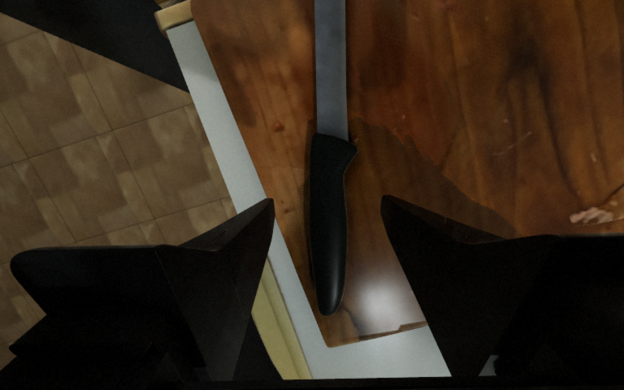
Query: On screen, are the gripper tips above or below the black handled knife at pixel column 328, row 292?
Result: Above.
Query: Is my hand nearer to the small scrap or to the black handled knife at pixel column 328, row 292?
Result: The black handled knife.
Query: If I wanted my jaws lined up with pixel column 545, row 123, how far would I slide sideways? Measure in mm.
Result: Right 154 mm.
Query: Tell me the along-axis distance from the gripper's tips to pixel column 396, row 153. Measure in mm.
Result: ~53 mm.
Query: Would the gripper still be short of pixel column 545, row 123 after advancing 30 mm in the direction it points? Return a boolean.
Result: True
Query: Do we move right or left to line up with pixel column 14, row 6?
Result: Left.
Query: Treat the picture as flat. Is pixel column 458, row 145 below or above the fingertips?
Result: Above.
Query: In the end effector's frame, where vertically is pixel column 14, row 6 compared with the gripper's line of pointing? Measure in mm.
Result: Up 129 mm.
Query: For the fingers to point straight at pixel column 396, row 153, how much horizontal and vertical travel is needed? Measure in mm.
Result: Right 53 mm, up 14 mm.
